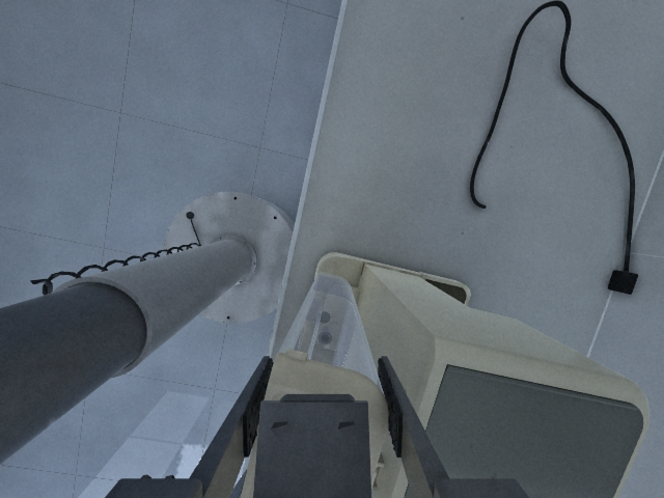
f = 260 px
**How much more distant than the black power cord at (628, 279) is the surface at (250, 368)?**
88.0 cm

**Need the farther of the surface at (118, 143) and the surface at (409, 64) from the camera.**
The surface at (118, 143)

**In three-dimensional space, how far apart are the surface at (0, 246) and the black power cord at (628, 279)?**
217.1 cm

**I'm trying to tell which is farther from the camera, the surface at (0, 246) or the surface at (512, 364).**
The surface at (0, 246)

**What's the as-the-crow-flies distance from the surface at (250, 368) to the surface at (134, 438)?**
71.8 cm

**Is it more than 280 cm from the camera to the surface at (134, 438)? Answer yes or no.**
No

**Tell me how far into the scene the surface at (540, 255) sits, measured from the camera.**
45.9 cm

